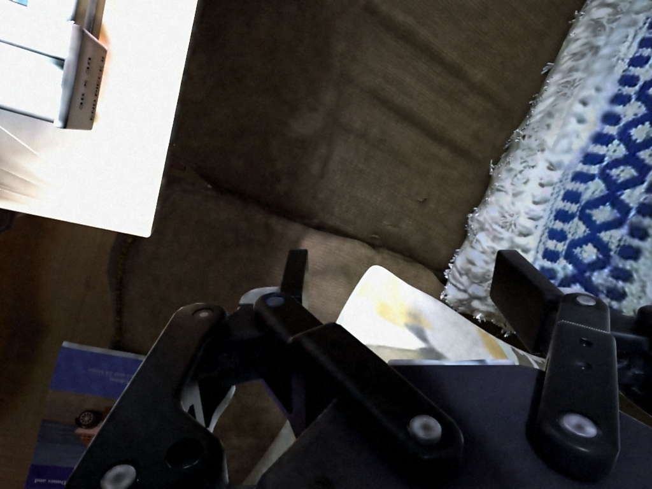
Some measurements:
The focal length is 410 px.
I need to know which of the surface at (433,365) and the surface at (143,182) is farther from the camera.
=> The surface at (143,182)
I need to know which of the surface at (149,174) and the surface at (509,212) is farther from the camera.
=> The surface at (509,212)
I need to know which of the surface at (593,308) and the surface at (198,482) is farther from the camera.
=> The surface at (593,308)
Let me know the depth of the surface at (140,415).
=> 3.0 inches
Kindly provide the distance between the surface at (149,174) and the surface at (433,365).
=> 6.6 inches
